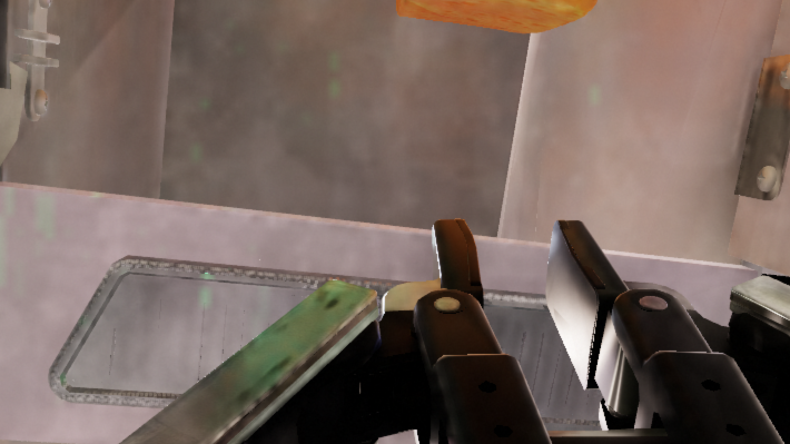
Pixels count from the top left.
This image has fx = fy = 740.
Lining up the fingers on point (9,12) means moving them 13.1 cm left and 4.7 cm up.
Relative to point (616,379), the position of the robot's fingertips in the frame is higher.
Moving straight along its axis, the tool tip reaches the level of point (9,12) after 6.1 cm.
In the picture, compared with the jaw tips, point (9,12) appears higher.
